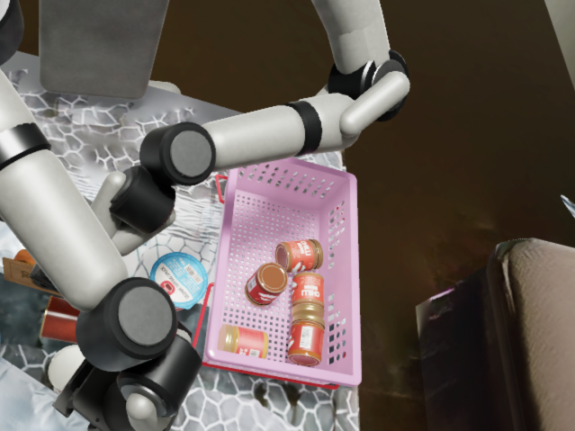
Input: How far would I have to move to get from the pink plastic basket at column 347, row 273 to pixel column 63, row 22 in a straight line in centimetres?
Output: 53.1 centimeters
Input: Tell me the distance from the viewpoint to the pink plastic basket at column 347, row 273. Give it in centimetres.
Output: 80.6 centimeters
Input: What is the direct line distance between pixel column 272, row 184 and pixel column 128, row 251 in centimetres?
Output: 36.8 centimeters
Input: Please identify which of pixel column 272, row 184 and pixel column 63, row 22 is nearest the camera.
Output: Pixel column 63, row 22
